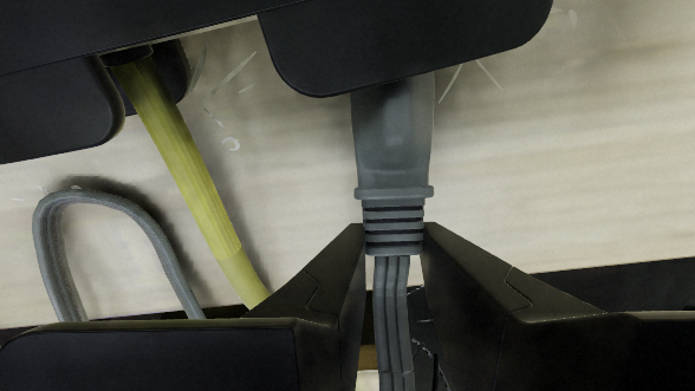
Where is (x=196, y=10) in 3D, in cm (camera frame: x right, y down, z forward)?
(-2.8, -3.5, 7.1)

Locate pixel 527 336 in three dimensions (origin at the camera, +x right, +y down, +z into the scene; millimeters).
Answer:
(25, 19, 50)

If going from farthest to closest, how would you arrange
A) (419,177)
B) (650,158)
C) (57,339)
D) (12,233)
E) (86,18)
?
(12,233)
(650,158)
(419,177)
(86,18)
(57,339)

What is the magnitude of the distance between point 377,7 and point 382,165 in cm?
3.7

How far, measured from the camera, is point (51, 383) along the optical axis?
3.7cm

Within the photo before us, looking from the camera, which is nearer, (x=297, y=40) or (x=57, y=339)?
(x=57, y=339)

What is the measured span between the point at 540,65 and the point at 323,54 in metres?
0.079

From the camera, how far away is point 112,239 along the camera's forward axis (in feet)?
0.498

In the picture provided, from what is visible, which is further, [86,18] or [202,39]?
[202,39]

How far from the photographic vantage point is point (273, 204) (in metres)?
0.143

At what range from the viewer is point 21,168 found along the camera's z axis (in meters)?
0.138

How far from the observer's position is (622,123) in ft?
0.410

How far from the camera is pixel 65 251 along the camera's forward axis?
0.488 feet

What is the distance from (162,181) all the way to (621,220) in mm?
175

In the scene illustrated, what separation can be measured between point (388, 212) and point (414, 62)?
3.8cm

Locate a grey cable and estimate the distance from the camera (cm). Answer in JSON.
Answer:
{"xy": [56, 265], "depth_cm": 14.5}

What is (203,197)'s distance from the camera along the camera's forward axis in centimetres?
11.9

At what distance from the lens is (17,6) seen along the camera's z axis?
0.236 feet
